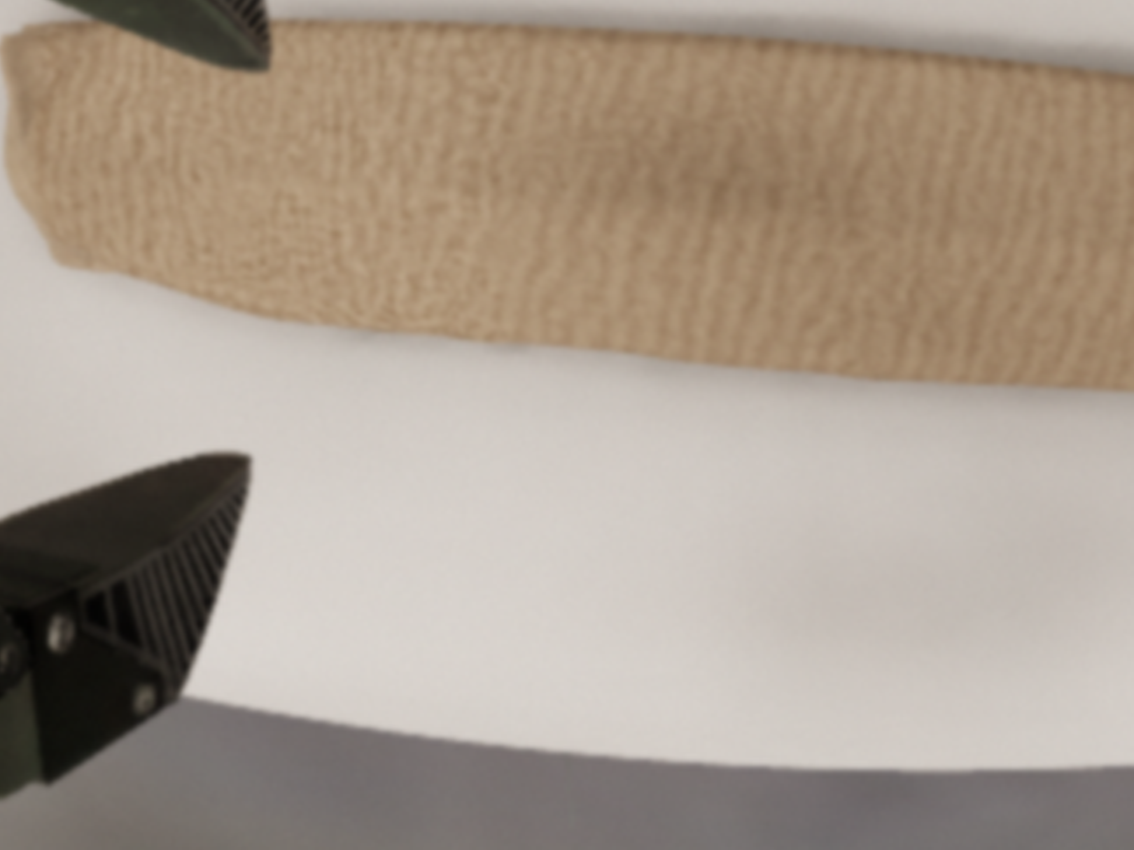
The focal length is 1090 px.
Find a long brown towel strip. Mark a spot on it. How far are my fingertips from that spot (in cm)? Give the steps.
Where the fingertips would meet: pixel (256, 262), depth ≈ 19.7 cm
Long brown towel strip: pixel (1058, 229), depth ≈ 26.6 cm
Ahead = object depth − fingertip depth = 26.6 − 19.7 = 6.9 cm
Right of the fingertips ≈ 17.8 cm
Down from the fingertips ≈ -1.0 cm
Distance = √(ahead² + right² + down²) = √(6.9² + 17.8² + (-1.0)²) = 19.1 cm
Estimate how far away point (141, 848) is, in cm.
159.5
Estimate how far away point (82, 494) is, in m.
0.155
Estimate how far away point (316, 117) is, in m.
0.282
